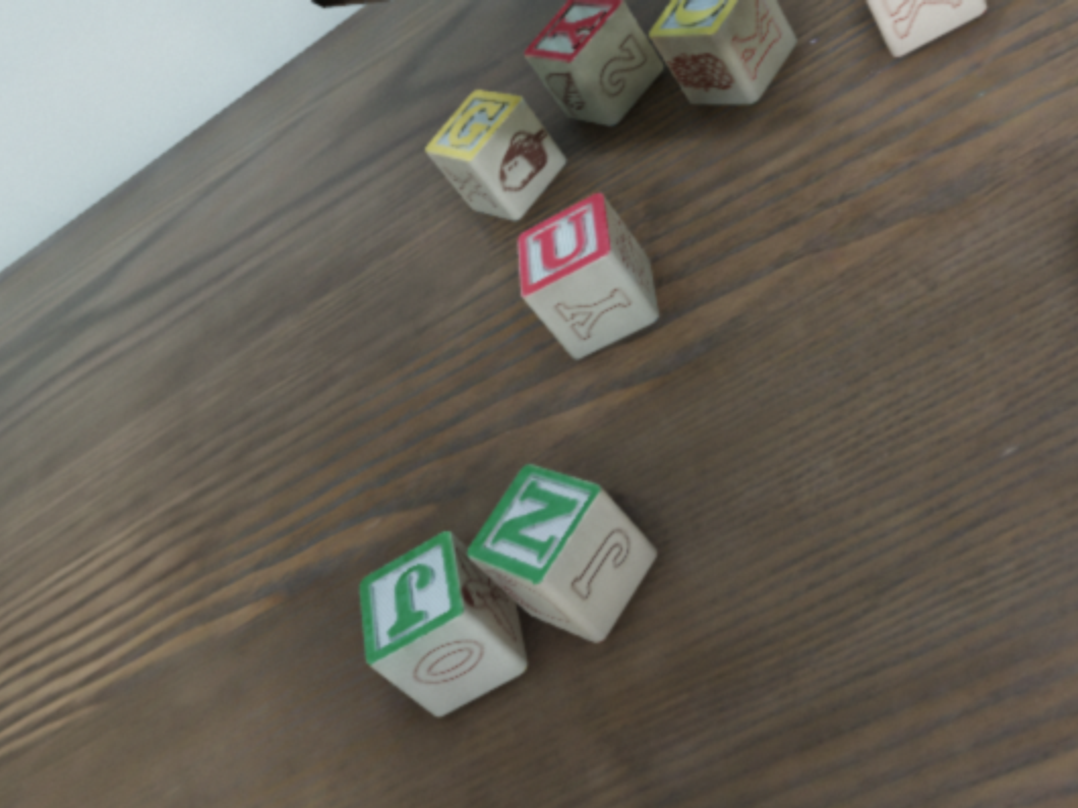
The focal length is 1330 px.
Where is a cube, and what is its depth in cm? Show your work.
Location: (721, 58)
Opposite edges: (661, 52), (789, 52)
Size in pixels = 789 - 661 = 128 px
True size ≈ 4.1 cm
Distance = focal length * true size / size in pixels = 1330 * 4.1 / 128 = 42.6 cm
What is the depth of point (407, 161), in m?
0.538
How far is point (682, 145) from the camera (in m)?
0.439
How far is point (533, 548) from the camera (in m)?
0.324
